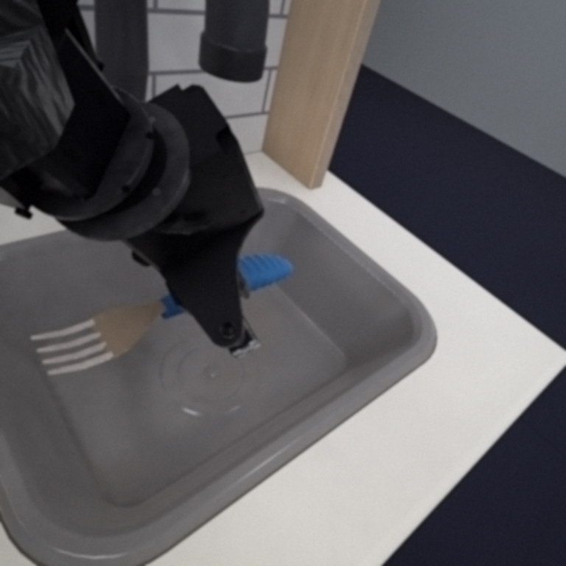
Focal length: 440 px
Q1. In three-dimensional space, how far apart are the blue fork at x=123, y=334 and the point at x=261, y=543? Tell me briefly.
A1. Best guess: 10.9 cm.

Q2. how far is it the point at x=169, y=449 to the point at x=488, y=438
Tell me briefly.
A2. About 17.5 cm apart.

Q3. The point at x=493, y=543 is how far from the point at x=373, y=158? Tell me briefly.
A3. Around 132.1 cm, point to point.

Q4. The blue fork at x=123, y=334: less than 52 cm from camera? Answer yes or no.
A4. Yes

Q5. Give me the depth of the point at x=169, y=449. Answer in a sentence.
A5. The depth is 25.2 cm.

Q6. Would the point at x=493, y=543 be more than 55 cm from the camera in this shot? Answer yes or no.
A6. Yes

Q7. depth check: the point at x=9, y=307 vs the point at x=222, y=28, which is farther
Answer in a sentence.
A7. The point at x=9, y=307 sits farther back.

